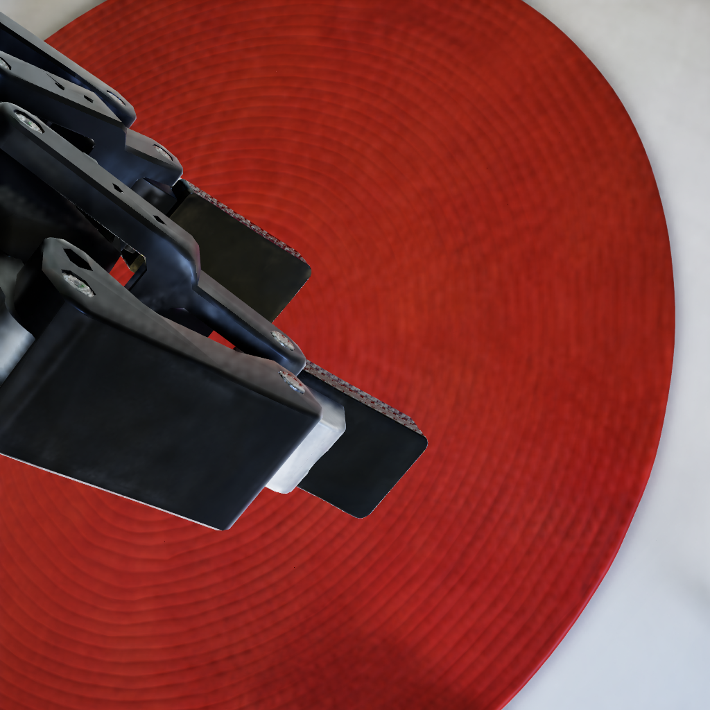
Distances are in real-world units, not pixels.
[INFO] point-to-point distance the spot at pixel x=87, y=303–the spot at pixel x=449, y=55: 16 in
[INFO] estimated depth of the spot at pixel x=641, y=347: 22 in
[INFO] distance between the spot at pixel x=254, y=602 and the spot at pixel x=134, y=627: 2 in
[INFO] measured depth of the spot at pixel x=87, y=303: 9 in
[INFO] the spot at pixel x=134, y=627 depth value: 24 in
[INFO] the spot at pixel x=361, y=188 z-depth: 25 in
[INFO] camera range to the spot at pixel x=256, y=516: 23 in
